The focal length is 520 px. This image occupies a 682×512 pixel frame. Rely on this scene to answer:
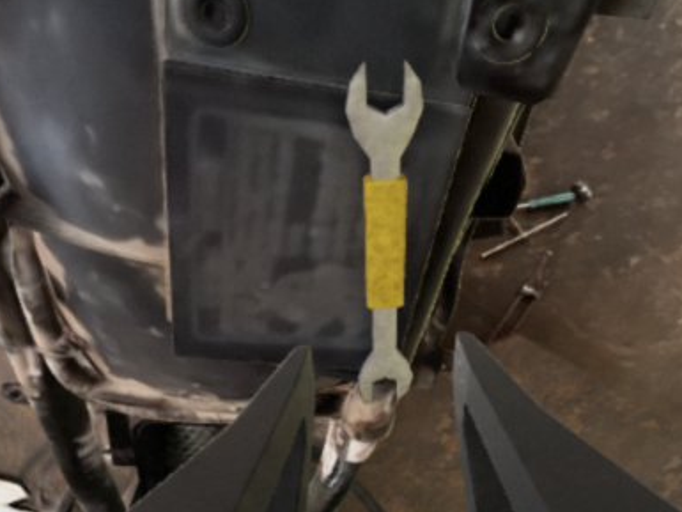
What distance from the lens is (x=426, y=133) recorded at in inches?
5.72

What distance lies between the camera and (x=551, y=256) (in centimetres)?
105.8

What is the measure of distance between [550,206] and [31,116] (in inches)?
39.02

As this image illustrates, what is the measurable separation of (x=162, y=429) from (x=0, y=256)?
0.951ft

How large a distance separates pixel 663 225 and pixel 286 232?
42.92 inches

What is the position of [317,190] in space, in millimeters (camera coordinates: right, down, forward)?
(-7, -19, 153)

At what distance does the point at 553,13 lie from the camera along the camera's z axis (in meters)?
0.11

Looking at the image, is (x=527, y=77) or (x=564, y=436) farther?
(x=527, y=77)

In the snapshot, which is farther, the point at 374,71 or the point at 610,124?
the point at 610,124

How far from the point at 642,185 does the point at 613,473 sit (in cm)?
108.1

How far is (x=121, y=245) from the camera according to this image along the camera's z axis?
18.6 cm

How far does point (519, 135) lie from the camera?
525 mm

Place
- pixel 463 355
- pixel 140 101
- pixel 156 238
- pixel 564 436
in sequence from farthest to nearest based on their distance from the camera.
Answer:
pixel 156 238
pixel 140 101
pixel 463 355
pixel 564 436

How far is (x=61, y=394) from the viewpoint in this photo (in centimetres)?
29.2

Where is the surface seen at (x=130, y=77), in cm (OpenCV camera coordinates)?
(-5.9, -5.0, 14.9)

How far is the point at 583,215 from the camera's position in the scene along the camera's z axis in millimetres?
1016

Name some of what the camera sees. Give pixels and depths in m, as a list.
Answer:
- small spanner (390, 124): 0.137 m

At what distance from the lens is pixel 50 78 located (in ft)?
0.51
